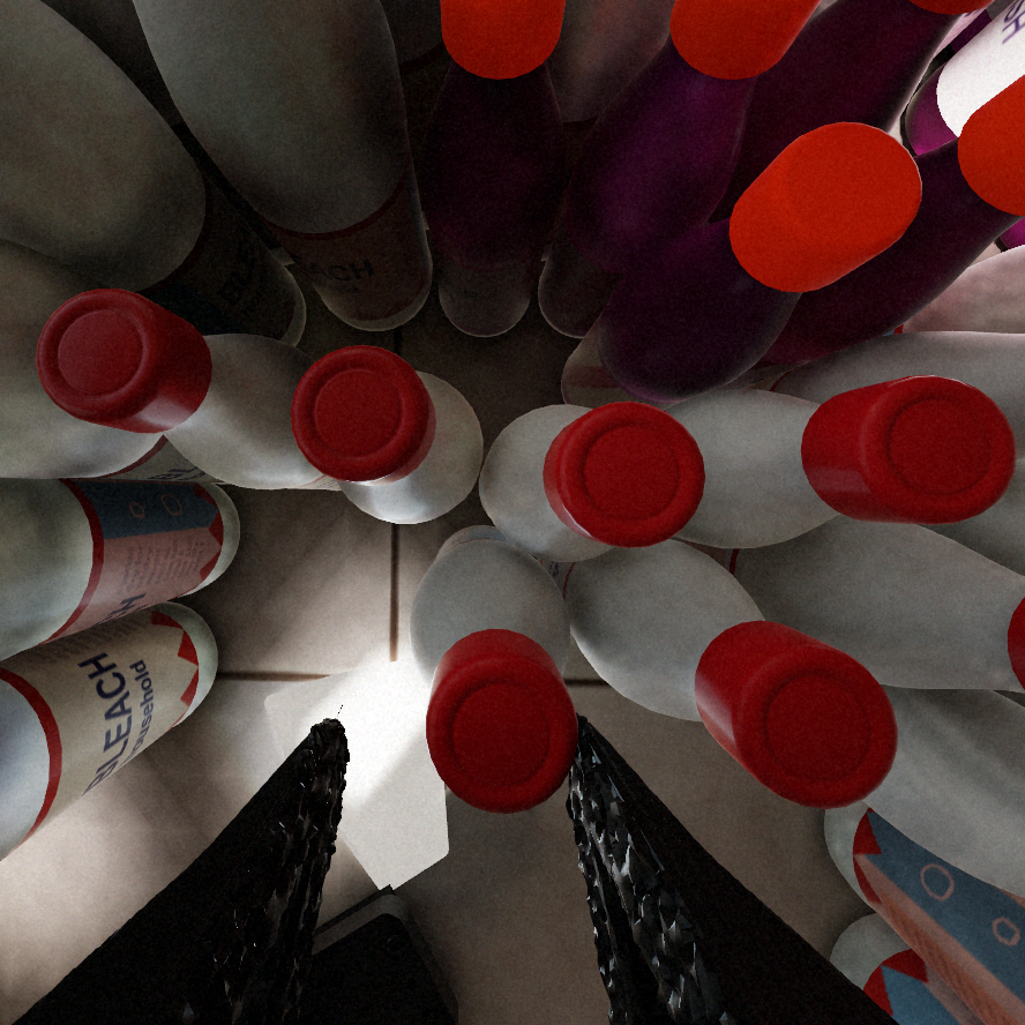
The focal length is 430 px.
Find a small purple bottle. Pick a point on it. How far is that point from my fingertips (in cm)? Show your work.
Where the fingertips would meet: pixel (454, 739), depth ≈ 9.0 cm
Small purple bottle: pixel (480, 164), depth ≈ 13.0 cm
Ahead = object depth - fingertip depth = 13.0 - 9.0 = 4.0 cm
Right of the fingertips ≈ 0.8 cm
Down from the fingertips ≈ -14.8 cm
Total distance = √(ahead² + right² + down²) = √(4.0² + 0.8² + (-14.8)²) = 15.4 cm
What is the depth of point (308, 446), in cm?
8.5
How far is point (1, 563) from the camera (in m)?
0.121
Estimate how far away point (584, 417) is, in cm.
8.4
